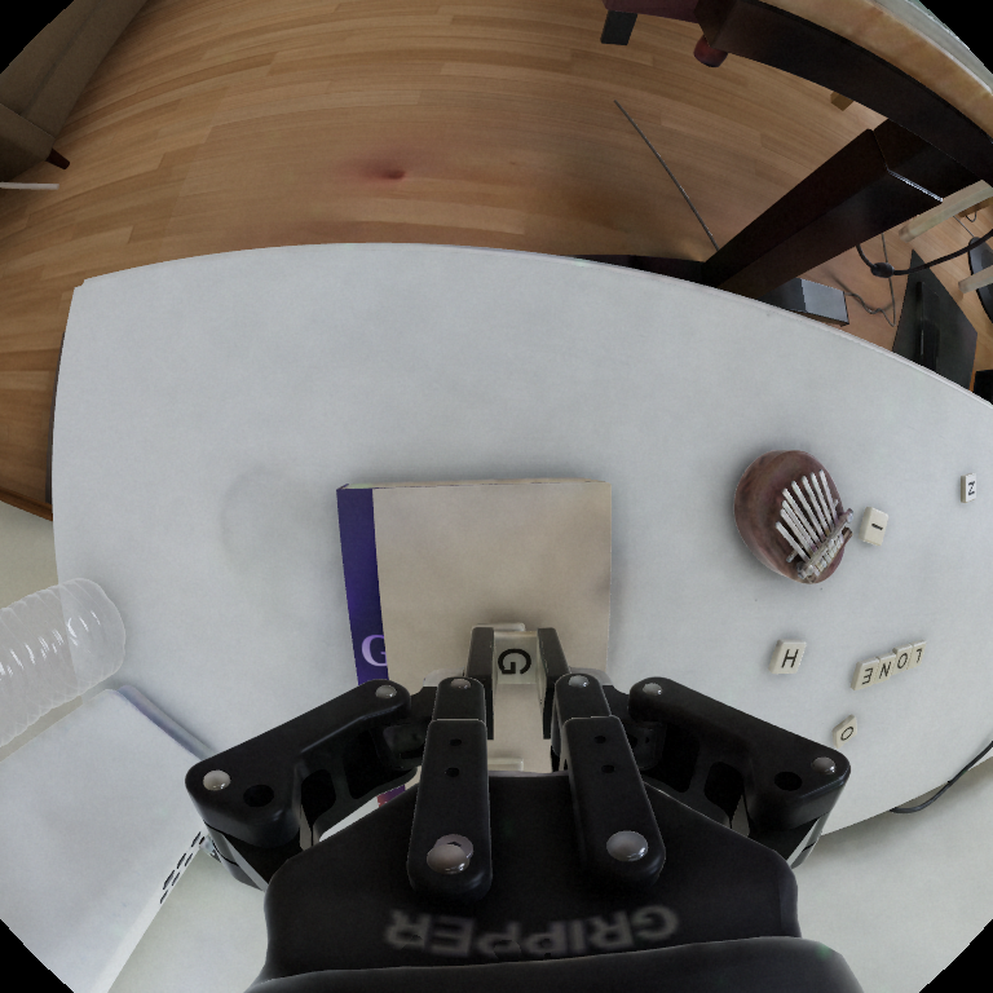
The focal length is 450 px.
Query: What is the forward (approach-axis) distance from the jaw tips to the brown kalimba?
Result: 2.8 cm
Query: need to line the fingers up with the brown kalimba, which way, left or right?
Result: Right
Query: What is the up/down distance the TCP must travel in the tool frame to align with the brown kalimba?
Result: Up: 5.0 cm
